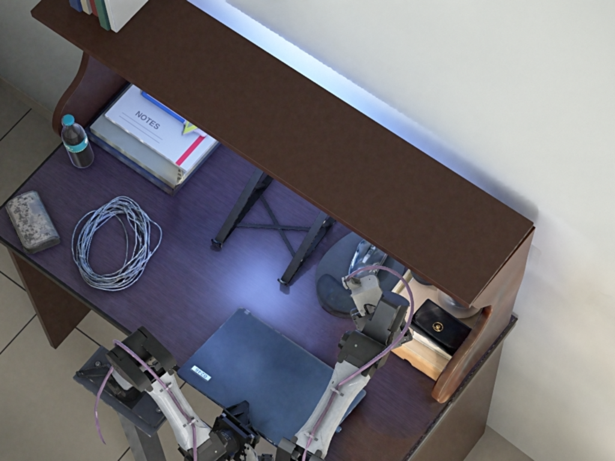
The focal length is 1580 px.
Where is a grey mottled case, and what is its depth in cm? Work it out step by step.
Location: (28, 203)
Opposite edges: (17, 195), (44, 249)
Apparent size = sqrt((44 - 17)**2 + (249 - 195)**2) = 60 px
True size ~ 14.1 cm
Distance = focal length * true size / apparent size = 1580 * 14.1 / 60 = 371.3 cm
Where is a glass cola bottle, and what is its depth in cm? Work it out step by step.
Location: (75, 152)
Opposite edges: (64, 145), (87, 136)
Apparent size = sqrt((87 - 64)**2 + (145 - 136)**2) = 25 px
True size ~ 5.5 cm
Distance = focal length * true size / apparent size = 1580 * 5.5 / 25 = 347.6 cm
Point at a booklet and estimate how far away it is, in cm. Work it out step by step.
Location: (140, 122)
Opposite edges: (147, 146), (169, 114)
Apparent size = sqrt((169 - 147)**2 + (146 - 114)**2) = 39 px
True size ~ 9.5 cm
Distance = focal length * true size / apparent size = 1580 * 9.5 / 39 = 384.9 cm
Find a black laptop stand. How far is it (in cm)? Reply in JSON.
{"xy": [318, 235], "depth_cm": 362.2}
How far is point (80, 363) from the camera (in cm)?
431.2
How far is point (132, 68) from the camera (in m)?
3.24
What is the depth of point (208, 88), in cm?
321.6
